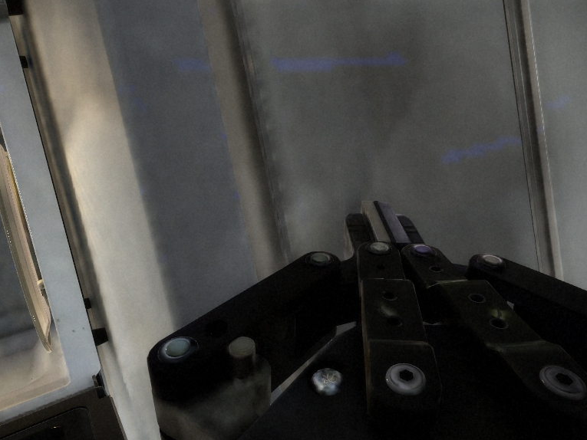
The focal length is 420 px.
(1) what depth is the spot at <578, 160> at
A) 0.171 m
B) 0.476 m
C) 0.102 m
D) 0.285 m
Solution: D
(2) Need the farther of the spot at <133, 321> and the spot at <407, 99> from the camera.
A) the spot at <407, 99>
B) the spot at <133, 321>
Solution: B
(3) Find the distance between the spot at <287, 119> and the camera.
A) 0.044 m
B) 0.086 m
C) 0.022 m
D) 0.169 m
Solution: D
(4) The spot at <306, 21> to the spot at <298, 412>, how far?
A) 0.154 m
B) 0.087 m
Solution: A
